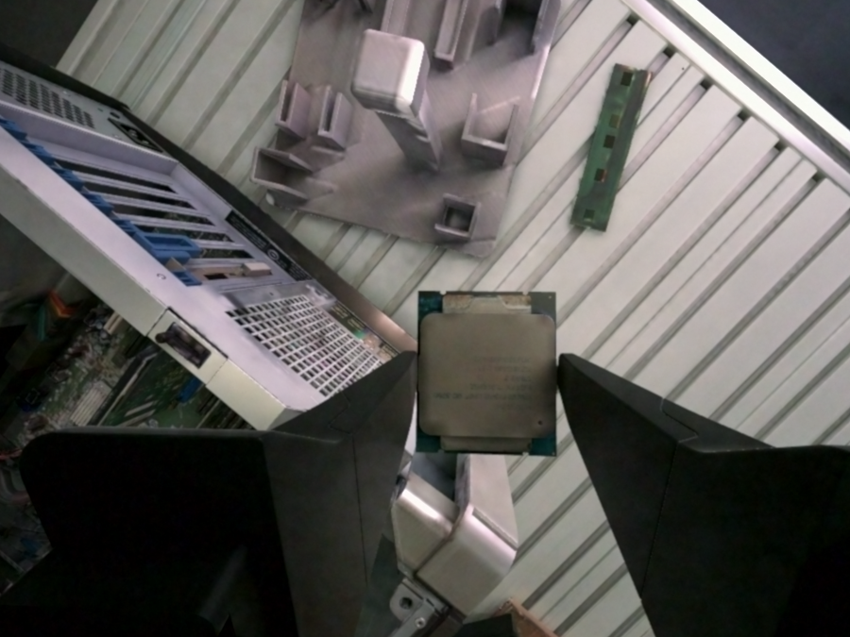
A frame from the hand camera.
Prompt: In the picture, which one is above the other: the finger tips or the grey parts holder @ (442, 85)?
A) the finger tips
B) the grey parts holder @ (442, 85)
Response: B) the grey parts holder @ (442, 85)

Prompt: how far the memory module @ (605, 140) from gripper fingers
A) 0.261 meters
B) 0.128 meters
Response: A) 0.261 meters

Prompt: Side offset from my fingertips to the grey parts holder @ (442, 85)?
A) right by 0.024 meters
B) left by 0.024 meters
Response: B) left by 0.024 meters

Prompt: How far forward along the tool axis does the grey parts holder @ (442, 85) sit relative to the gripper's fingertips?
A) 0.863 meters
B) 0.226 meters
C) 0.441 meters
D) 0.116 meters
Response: B) 0.226 meters

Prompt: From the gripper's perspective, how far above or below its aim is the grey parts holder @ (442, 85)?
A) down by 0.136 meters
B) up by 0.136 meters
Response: B) up by 0.136 meters

